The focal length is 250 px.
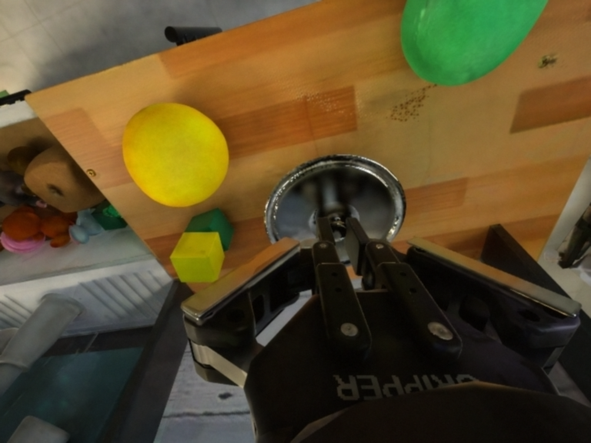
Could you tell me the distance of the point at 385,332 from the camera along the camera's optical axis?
78 mm

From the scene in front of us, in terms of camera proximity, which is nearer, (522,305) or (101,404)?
(522,305)

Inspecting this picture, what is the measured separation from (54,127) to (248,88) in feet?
0.486

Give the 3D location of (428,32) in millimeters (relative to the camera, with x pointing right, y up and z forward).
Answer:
(58, 83, 109)

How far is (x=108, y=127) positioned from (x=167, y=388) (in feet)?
0.770

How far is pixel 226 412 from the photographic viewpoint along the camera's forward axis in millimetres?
215

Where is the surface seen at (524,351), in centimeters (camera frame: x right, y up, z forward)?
(7.3, -4.2, 8.0)

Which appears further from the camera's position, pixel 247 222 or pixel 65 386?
pixel 65 386

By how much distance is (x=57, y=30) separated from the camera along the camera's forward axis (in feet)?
1.986

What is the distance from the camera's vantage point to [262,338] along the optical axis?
0.851 feet

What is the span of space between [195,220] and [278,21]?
6.32 inches

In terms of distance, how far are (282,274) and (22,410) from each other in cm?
34.4

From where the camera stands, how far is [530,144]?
0.625ft

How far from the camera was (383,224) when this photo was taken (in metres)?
0.181

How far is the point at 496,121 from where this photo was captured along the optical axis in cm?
18.0

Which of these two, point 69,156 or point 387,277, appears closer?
point 387,277

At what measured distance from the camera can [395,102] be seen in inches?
6.79
